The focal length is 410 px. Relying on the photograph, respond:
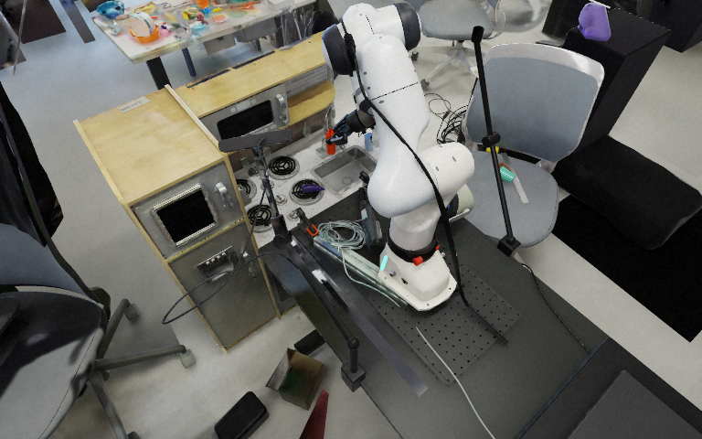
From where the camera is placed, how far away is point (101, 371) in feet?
5.230

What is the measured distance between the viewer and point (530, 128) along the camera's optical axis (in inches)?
67.35

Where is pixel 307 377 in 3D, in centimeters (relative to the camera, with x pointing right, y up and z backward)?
(-16.5, -60.0, -157.8)

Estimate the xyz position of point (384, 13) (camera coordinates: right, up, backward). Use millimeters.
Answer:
(69, 427, -860)

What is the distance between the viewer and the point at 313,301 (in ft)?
3.793

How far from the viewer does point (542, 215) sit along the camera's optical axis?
5.407ft

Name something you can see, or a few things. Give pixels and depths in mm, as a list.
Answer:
- refrigerator door (194,221): 1168 mm
- sink (332,172): 1750 mm
- carton (294,386): 1558 mm

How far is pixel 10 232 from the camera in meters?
1.121

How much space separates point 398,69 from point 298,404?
133.4 cm

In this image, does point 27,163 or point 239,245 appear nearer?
point 27,163

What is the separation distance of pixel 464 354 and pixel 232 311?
0.920 meters

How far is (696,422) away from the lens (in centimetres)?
88.7

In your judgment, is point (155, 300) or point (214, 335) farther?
point (155, 300)

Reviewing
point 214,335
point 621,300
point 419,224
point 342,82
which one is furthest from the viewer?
point 342,82

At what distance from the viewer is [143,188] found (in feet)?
3.342

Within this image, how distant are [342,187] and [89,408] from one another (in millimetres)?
1335

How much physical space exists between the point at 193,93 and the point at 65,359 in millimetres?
875

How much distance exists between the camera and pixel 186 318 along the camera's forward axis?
1.879m
